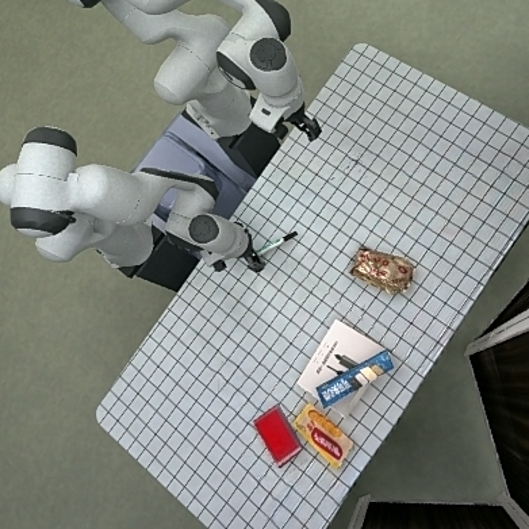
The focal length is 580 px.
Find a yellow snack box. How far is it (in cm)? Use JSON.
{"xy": [314, 424], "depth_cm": 151.8}
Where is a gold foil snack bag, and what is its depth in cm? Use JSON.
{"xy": [399, 275], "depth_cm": 155.0}
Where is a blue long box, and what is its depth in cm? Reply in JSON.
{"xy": [352, 378], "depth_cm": 145.3}
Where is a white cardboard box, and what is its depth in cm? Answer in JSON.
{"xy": [349, 349], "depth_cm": 151.8}
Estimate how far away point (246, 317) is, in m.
1.651
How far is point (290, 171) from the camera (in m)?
1.732
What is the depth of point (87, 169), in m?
1.124
